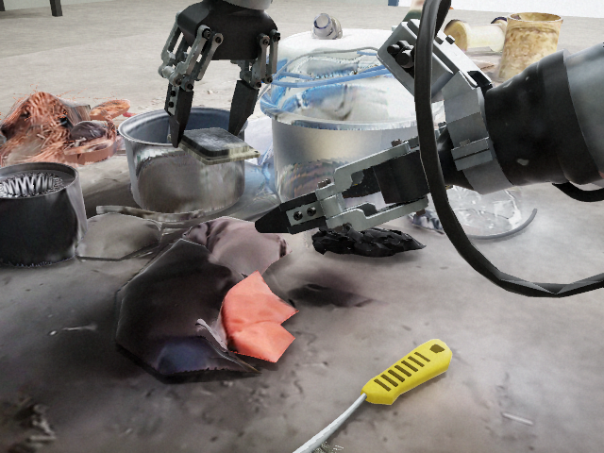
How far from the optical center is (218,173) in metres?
0.711

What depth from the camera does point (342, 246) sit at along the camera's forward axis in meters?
0.628

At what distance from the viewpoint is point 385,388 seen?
42.8 centimetres

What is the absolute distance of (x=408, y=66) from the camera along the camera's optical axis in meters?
0.277

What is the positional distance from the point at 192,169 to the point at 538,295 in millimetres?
537

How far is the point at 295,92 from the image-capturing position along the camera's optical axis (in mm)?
649

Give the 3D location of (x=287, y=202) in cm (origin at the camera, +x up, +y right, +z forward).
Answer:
(1.4, -0.9, 32.2)

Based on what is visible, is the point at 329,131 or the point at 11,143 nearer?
the point at 329,131

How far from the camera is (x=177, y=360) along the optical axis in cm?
44.8

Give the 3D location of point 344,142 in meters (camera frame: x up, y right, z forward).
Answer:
(0.100, 0.051, 0.654)

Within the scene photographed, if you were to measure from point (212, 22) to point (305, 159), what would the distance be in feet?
0.885

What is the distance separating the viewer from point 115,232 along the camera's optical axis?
2.124 feet

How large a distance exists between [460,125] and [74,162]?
74.1 cm

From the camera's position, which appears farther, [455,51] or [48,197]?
[48,197]

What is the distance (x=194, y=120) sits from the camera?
82.6 centimetres

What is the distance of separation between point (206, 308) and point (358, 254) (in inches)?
7.84

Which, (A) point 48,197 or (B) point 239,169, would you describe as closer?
(A) point 48,197
